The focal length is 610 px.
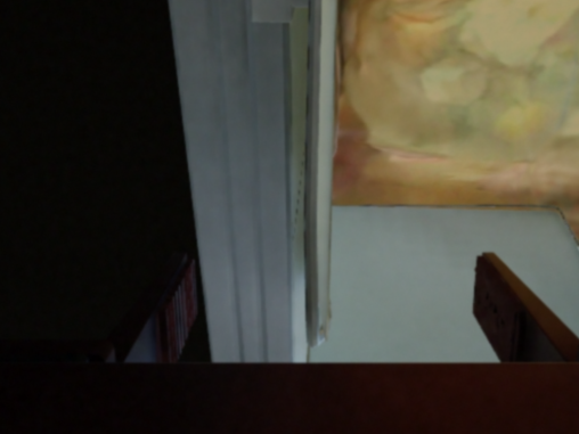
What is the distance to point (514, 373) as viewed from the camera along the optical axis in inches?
4.28

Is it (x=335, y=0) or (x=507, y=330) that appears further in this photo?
(x=335, y=0)

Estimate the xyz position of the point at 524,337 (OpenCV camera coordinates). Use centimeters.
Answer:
(6.2, 3.2, 15.9)

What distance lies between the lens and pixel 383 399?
10.2 centimetres

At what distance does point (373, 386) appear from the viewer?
105 mm

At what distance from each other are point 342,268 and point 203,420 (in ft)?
1.820

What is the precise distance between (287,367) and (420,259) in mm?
565

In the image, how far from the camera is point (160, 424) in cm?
9.7

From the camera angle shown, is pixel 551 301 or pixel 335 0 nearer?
pixel 335 0

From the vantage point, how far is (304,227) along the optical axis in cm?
18.8

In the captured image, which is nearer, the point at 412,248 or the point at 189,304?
the point at 189,304

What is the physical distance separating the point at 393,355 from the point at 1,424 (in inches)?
18.56

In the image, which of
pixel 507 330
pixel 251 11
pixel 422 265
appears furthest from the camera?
pixel 422 265

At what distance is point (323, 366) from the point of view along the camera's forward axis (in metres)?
0.112

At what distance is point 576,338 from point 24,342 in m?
0.124

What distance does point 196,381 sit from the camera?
10.8cm

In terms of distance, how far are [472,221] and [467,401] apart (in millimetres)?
647

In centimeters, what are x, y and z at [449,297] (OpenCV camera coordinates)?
(16.1, 8.1, 60.3)

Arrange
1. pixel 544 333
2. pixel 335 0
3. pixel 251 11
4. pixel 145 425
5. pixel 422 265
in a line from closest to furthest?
pixel 145 425 → pixel 544 333 → pixel 335 0 → pixel 251 11 → pixel 422 265

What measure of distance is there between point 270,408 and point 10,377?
4.8cm

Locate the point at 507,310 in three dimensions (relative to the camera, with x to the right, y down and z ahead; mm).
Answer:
(60, 26, 166)

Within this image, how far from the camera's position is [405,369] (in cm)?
11.1

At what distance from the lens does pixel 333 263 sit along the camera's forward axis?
0.654m
